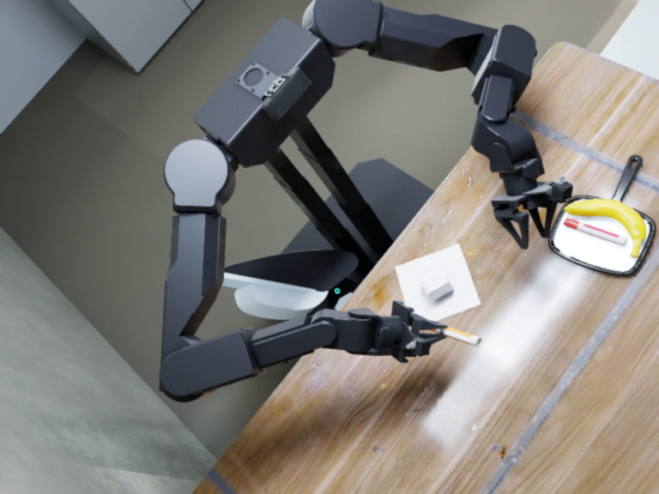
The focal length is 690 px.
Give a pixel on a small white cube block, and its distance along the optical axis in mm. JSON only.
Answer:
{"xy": [437, 277], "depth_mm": 1417}

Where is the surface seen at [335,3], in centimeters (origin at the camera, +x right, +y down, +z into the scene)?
(1.2, -44.9, 126.8)

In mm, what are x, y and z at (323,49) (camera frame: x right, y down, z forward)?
(-10, -365, 1266)

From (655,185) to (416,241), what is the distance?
19.61 inches

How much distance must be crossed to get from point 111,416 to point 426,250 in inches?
44.87

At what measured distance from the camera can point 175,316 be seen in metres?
1.23

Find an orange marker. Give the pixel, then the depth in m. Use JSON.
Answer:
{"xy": [458, 337], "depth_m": 1.262}

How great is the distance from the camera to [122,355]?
274.1 cm

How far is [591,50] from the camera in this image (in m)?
2.55

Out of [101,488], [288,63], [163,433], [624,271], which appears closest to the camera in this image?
[288,63]

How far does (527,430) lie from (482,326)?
0.22 m

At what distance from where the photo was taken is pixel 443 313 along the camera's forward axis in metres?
1.44

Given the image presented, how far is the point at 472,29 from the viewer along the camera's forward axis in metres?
1.38

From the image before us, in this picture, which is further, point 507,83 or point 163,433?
point 163,433

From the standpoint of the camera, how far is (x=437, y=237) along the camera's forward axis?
1.51 m

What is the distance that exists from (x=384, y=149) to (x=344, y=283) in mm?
937

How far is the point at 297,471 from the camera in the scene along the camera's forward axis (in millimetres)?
1416

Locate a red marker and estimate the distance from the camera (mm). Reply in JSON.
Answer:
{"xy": [613, 237], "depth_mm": 1356}

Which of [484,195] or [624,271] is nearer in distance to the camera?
[624,271]

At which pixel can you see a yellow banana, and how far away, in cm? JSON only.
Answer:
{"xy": [609, 210], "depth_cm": 136.5}

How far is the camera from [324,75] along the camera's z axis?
4.292 feet
